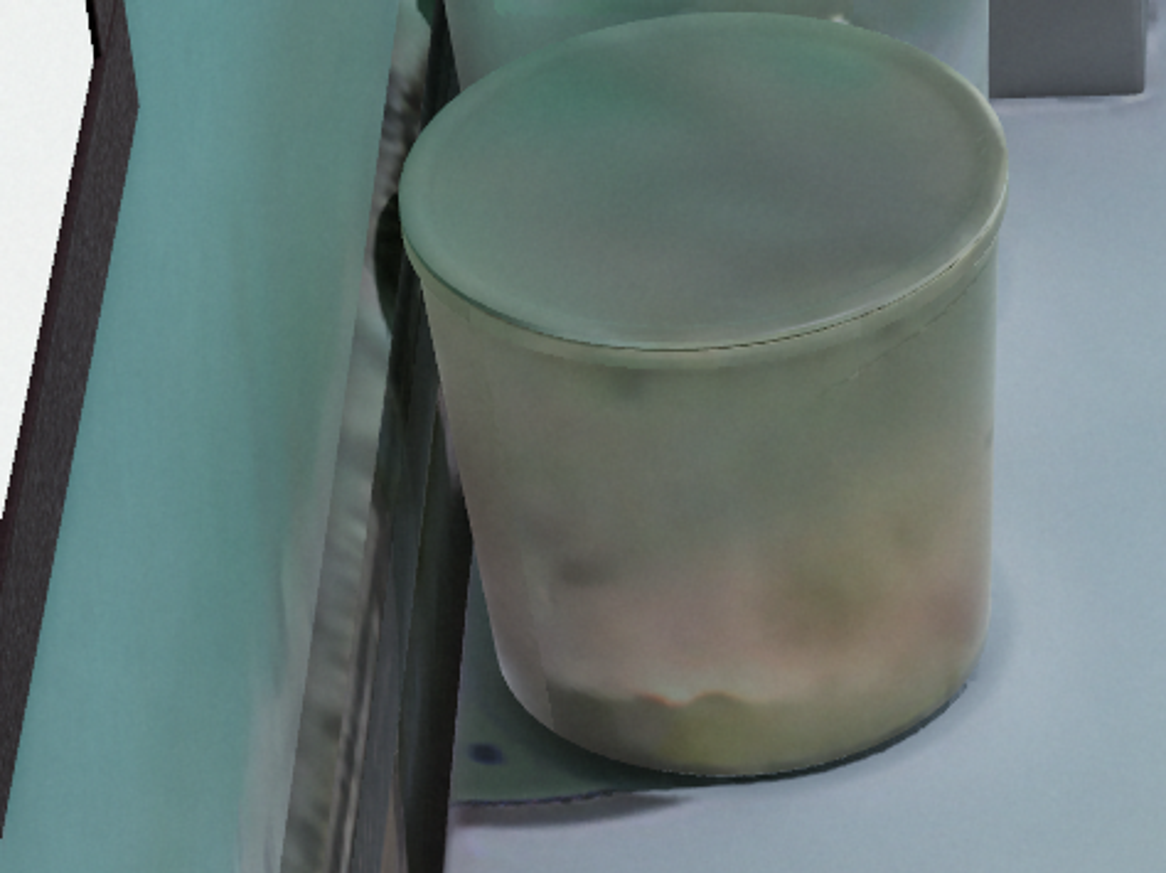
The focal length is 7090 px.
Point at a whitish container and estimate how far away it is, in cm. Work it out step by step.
Pixel: (862, 529)
Endpoints: (467, 507), (993, 469)
Apparent size = √((993 - 467)² + (507 - 469)²) = 527 px
Physical size ≈ 22.4 cm
Depth = focal length × physical size / apparent size = 7090 × 22.4 / 527 = 301.4 cm
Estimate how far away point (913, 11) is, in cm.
314.8
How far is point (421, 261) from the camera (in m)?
2.94
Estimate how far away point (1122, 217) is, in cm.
337.6
